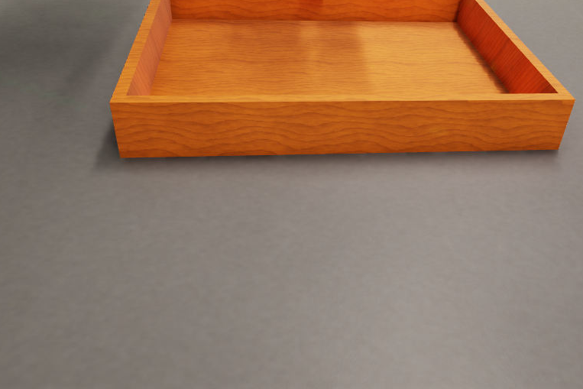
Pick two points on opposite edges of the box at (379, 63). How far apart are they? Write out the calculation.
True size ≈ 28.8 cm
Opposite edges: (123, 68), (539, 60)
Size in pixels = √((539 - 123)² + (68 - 60)²) = 416 px
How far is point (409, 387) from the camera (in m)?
0.236
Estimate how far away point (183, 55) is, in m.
0.464
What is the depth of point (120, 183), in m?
0.332
